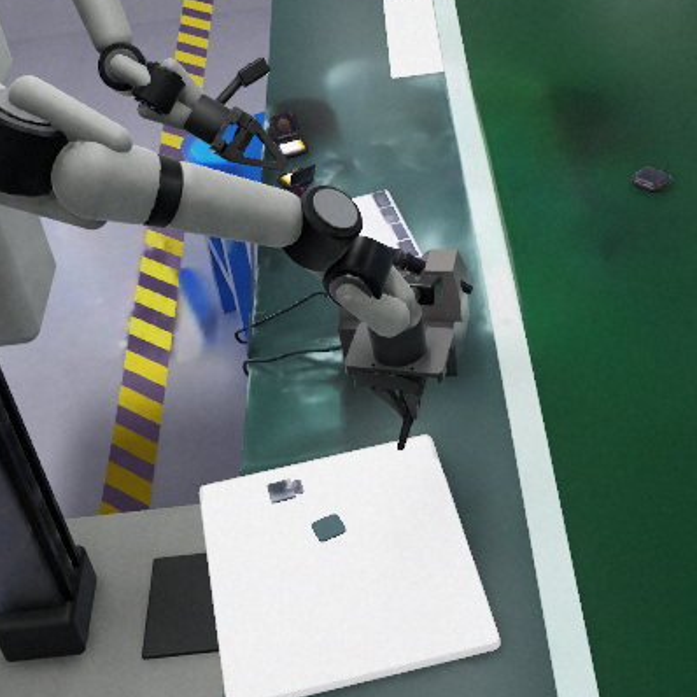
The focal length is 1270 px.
ok so point 675,456 and point 678,221, which one is further away from the camera in this shot -> point 678,221
How far away from the viewer does the white board at pixel 263,596 sit (metres)? A rough figure will do. -> 1.3 m
What is the depth value of point 133,429 (metres)? A rough figure will do. -> 2.7 m
what is distance of the white sheet at pixel 417,11 to the camera
Measure in metres. A rough figure will do. -> 2.3 m
Let me know the depth of point 239,372. Measure in metres. A rough figure will do. -> 2.8 m
If you stretched a string from the white sheet at pixel 417,11 straight to the white board at pixel 263,596, how long would it be (metres)? A rough figure will do. -> 1.3 m
Could you figure out which of point 202,260 and point 531,536 is farther away? -> point 202,260
I'd like to know the distance between point 675,456 and point 133,429. Measure in metres. A rough figure will do. -> 1.5 m
